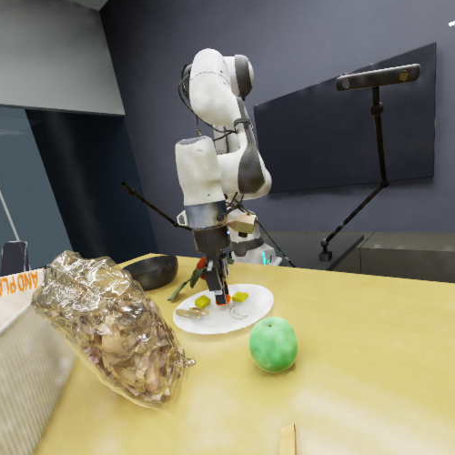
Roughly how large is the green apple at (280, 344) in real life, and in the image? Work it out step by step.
Actual span ~ 7.4 cm
Edge pixels: (248, 344), (298, 344)
Span in pixels = 298 - 248 = 50 px
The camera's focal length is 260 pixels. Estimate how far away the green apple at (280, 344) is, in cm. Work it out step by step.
Distance from the camera = focal length * actual span / span in pixels = 260 * 7.4 / 50 = 38.5 cm
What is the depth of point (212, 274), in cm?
52.9
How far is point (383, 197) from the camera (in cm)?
204.0
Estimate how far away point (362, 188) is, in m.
2.111
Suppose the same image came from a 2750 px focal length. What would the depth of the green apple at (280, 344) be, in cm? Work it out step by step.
Distance from the camera = focal length * actual span / span in pixels = 2750 * 7.4 / 50 = 407.0 cm
